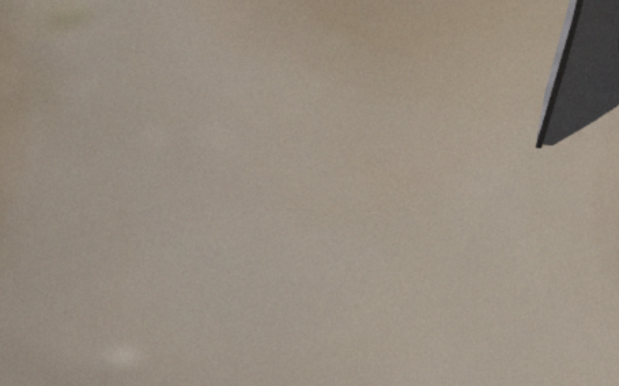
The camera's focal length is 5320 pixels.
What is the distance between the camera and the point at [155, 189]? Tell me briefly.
69.6 centimetres from the camera.
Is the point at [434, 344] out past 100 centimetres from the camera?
No.
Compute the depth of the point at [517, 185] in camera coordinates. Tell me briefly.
69.6 centimetres or so.
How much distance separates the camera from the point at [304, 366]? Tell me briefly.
Around 67.5 centimetres.
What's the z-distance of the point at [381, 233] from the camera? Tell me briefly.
Its depth is about 69.0 centimetres.
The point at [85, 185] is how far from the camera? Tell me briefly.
69.6 centimetres or so.
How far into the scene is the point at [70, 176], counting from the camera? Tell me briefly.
It's roughly 69.7 centimetres from the lens.
